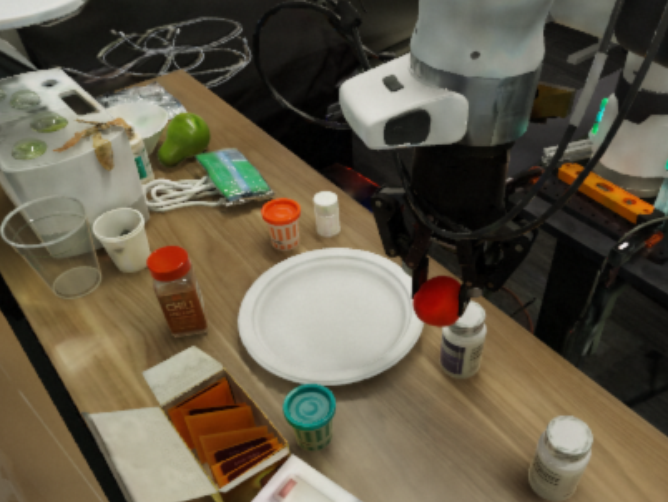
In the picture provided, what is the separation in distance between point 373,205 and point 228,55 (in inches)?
45.62

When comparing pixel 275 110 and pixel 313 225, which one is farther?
pixel 275 110

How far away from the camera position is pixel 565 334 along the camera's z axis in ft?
3.83

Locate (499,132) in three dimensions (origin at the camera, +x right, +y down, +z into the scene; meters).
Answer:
(0.108, -0.077, 0.395)

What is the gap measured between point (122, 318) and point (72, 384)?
0.10m

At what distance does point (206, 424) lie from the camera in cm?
56.6

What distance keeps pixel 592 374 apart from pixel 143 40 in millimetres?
1639

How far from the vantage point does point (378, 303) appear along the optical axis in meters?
0.75

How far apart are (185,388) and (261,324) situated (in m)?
0.16

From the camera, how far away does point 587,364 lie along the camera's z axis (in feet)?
6.33

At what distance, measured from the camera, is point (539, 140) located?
1193 mm

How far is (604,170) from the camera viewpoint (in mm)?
1055

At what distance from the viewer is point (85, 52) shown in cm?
159.8

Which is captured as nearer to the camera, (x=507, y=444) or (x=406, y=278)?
(x=507, y=444)

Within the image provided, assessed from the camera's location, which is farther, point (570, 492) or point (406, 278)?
point (406, 278)

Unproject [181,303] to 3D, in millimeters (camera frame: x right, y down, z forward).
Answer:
(-168, 60, 693)

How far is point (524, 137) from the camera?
1.21 meters
